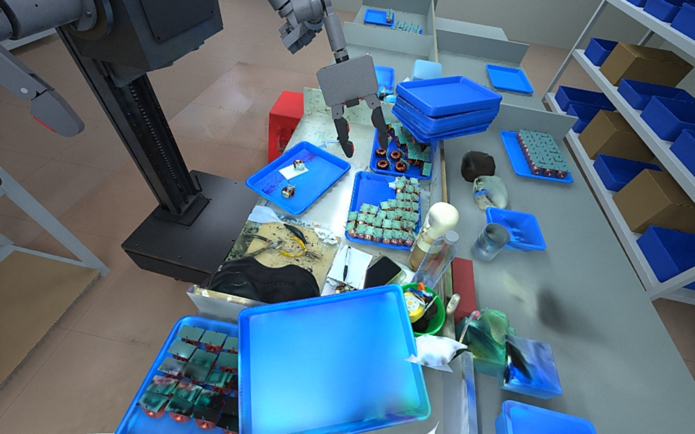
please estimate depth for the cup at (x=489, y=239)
844 millimetres.

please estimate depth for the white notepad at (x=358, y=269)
845 millimetres.

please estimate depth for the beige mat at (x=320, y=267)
846 millimetres.

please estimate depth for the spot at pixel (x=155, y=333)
1366 millimetres.

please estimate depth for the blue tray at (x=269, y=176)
1072 millimetres.

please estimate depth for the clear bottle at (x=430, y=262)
683 millimetres.

